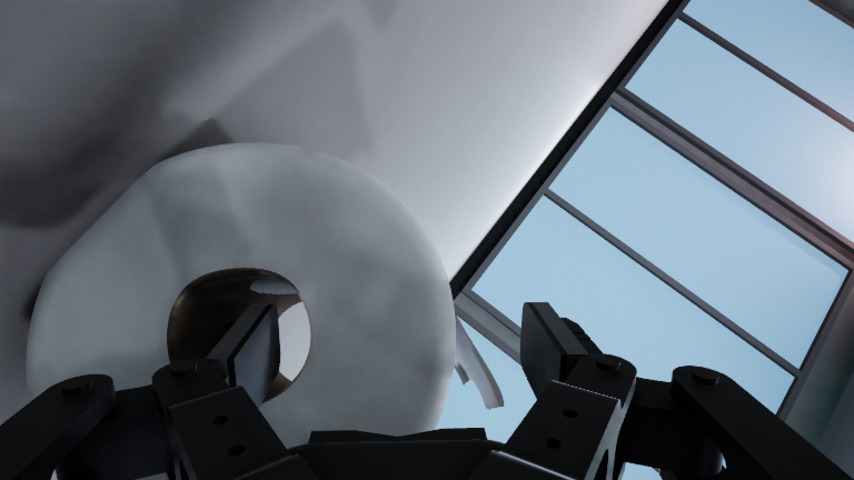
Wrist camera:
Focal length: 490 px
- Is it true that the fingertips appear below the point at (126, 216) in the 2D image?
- Yep
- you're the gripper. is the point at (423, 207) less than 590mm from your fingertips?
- Yep
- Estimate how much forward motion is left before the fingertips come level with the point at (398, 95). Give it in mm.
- 148mm
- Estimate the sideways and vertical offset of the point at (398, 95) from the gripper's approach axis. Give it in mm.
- 2mm left; 77mm up
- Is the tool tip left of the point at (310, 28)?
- Nope
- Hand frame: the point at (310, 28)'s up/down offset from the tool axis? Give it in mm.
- 94mm up
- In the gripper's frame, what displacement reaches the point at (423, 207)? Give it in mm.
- 22mm right; 39mm down; 430mm forward
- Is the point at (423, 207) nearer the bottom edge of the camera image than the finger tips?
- Nope
